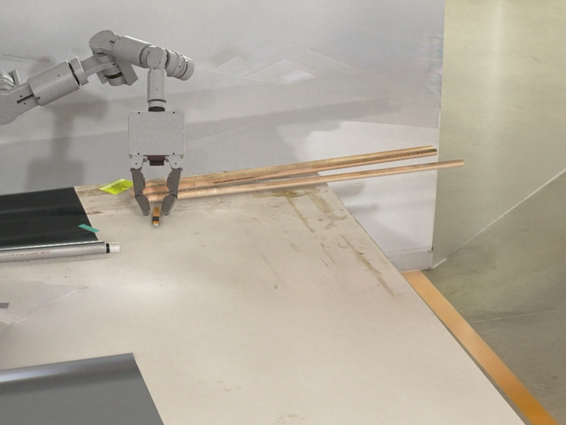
Any idea how far the point at (13, 373) is from the wooden dowel located at (409, 155), in cm? Round it. Don't use digits.
one hundred sixty-four centimetres

Which has more distance from the camera: the point at (173, 318) or the wooden dowel located at (409, 155)?
the wooden dowel located at (409, 155)

The point at (168, 204) — depth, in cm? Round it. Don't use digits.
four hundred forty-eight centimetres

Now find how far the lime green squeegee located at (118, 184) is from the black mat located at (14, 221). (in cm) Round it. Don't use digits.
thirty-six centimetres

is the lime green squeegee located at (118, 184) more distant from the lens than the point at (221, 346)
yes

please estimate depth for the black mat located at (14, 221)
(in cm) Round it. Don't use digits.
four hundred forty-eight centimetres

